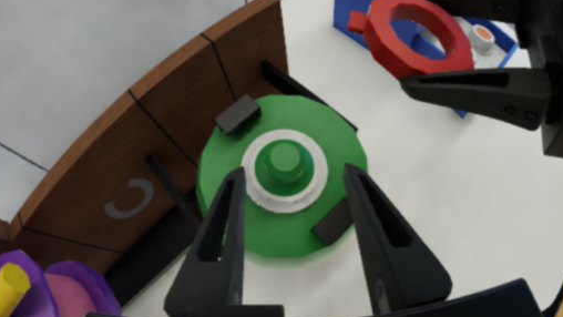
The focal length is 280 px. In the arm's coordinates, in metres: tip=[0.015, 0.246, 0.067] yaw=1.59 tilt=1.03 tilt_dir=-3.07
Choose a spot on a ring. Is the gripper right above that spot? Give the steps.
Ring: pixel (405, 62)
Spot straight below the gripper: (297, 191)
Offset right in the image ≈ 0.057 m
Offset up in the image ≈ 0.044 m
Image right, in the arm's axes = (cos(yaw), sin(yaw)) = (cos(1.59), sin(1.59)) = (-0.019, 1.000)
Image up, in the arm's axes = (-sin(yaw), cos(yaw)) = (-1.000, -0.019)
Move = offset right × image right + offset up × image up = 0.057 × (-0.019, 1.000) + 0.044 × (-1.000, -0.019) = (-0.045, 0.056) m
New position = tip + move = (0.015, 0.246) + (-0.045, 0.056) = (-0.030, 0.302) m
Distance to move = √((-0.045)² + 0.056²) = 0.072 m
Lined up (within 0.02 m)? 0.072 ≥ 0.02, so no
